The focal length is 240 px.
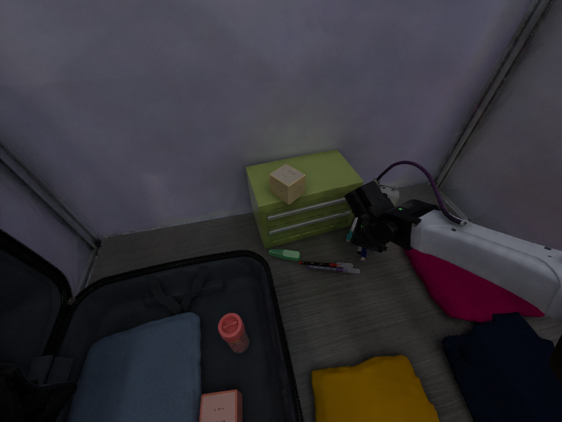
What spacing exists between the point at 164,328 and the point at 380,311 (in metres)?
0.486

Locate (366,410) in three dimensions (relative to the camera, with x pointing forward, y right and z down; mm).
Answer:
(426, 153, 355)

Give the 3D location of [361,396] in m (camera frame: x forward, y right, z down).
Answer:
(0.440, 0.147, 0.341)

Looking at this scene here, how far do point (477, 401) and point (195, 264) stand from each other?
2.007 feet

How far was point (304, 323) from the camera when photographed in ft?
1.825

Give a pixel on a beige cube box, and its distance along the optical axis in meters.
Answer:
(287,179), 0.538 meters

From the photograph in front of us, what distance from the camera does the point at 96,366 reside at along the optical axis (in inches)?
17.86

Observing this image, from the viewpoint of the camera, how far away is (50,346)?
42.9 centimetres

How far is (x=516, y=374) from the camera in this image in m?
0.457

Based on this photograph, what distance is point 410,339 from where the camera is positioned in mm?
527

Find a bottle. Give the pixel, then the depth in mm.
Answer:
[235,346], 458 mm

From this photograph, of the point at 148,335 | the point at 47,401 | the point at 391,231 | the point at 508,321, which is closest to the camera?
the point at 47,401

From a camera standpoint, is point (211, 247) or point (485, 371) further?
point (211, 247)

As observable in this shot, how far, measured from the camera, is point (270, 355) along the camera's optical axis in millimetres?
488

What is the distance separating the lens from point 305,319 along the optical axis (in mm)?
562

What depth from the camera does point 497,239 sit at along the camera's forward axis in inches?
11.70

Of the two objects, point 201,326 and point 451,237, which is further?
point 201,326

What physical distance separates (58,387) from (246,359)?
30.8cm

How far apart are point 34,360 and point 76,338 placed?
0.069 meters
